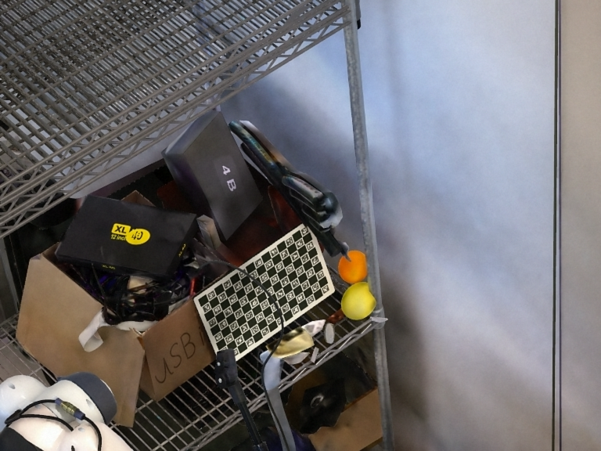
The depth of point (339, 407) is 463 centimeters.
Seen from the camera, the toy lemon near (360, 303) lies at a depth of 427 centimeters.
Along the camera's viewing axis, the black case near (134, 241) is 417 centimeters out.
The distance between the camera and the tilted black box near (194, 168) comes out to 424 centimeters.
The white strap near (91, 335) has a depth from the camera of 411 centimeters.
A straight line from the pale gold container near (291, 350) to the white strap near (91, 335) would be 42 centimeters long.
Taking depth into account, point (339, 407) and point (165, 400) are 44 centimeters apart.
